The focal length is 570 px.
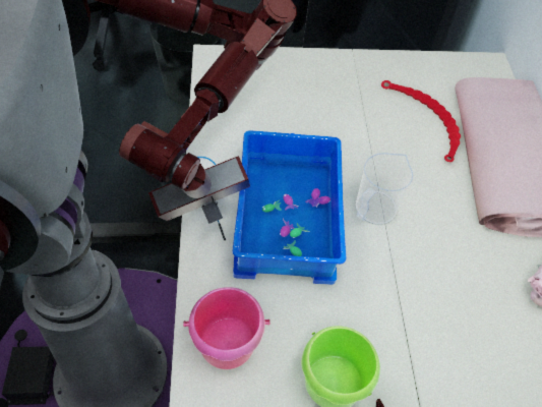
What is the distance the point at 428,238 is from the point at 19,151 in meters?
0.806

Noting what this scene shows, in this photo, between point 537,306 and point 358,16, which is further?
point 358,16

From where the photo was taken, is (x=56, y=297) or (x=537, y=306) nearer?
(x=56, y=297)

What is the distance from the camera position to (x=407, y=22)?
1965 mm

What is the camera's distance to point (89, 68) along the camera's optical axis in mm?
2403

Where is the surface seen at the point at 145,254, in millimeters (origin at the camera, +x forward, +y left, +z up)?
(1885, 411, -169)

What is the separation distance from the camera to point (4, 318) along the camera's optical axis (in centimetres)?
172.7

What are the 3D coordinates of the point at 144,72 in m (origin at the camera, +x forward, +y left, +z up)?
(2.408, 0.529, 0.549)

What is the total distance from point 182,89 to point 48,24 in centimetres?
166.1

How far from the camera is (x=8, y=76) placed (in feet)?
1.690

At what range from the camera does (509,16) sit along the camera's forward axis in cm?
146.6

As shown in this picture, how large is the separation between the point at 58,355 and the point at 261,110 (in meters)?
0.665

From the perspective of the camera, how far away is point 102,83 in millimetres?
2353

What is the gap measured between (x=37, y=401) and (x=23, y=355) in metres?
0.106

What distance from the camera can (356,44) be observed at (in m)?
2.033

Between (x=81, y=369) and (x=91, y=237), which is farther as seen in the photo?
(x=81, y=369)

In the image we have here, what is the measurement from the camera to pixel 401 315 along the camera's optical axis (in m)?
1.019
